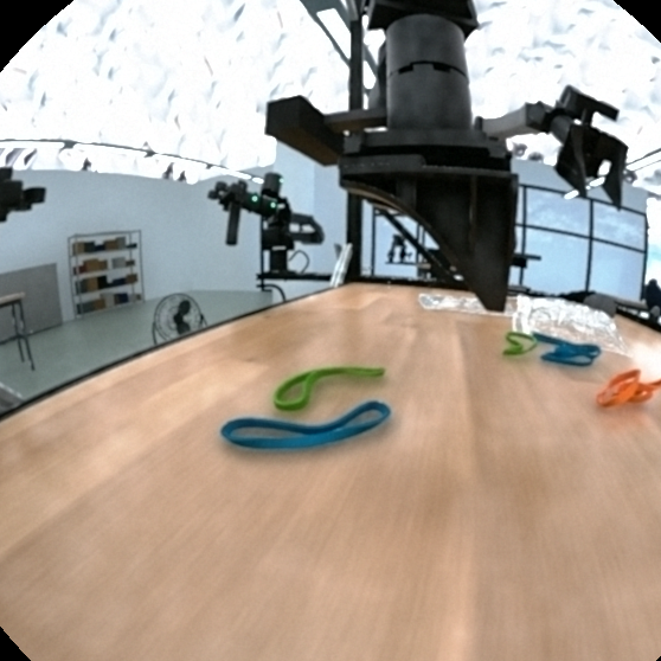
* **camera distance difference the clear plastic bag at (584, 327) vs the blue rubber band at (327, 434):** 15.1cm
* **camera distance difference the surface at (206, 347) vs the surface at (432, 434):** 12.2cm
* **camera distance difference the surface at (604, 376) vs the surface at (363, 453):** 6.3cm
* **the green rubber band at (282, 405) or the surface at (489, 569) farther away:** the green rubber band at (282, 405)
